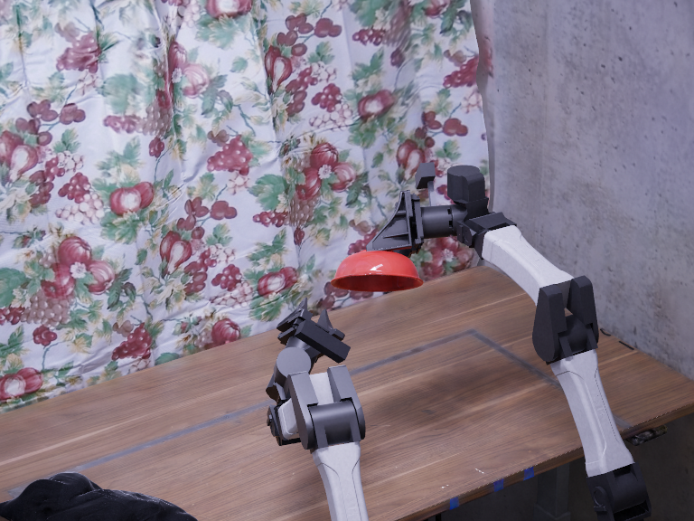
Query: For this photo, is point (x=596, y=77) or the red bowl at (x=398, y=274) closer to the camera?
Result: the red bowl at (x=398, y=274)
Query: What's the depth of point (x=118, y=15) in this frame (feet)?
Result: roughly 9.4 feet
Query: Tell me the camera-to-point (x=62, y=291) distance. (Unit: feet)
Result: roughly 9.9 feet
